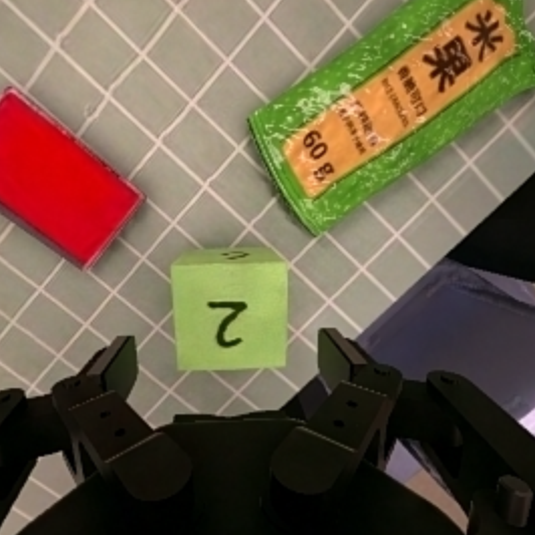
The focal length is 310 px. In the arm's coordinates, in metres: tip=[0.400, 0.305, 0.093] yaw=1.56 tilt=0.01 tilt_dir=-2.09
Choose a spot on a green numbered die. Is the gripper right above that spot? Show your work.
Green numbered die: at (236, 314)
Spot straight below the gripper: (226, 315)
Offset right in the image ≈ 0.006 m
Offset up in the image ≈ 0.000 m
Image right, in the arm's axes = (cos(yaw), sin(yaw)) = (cos(1.56), sin(1.56)) = (0.011, 1.000)
Image up, in the arm's axes = (-sin(yaw), cos(yaw)) = (-1.000, 0.011)
Move = offset right × image right + offset up × image up = 0.006 × (0.011, 1.000) + 0.000 × (-1.000, 0.011) = (0.000, 0.006) m
Target = tip + move = (0.400, 0.305) + (0.000, 0.006) = (0.400, 0.311) m
Distance to move = √(0.000² + 0.006²) = 0.006 m
Lined up (within 0.02 m)? 0.006 < 0.02, so yes
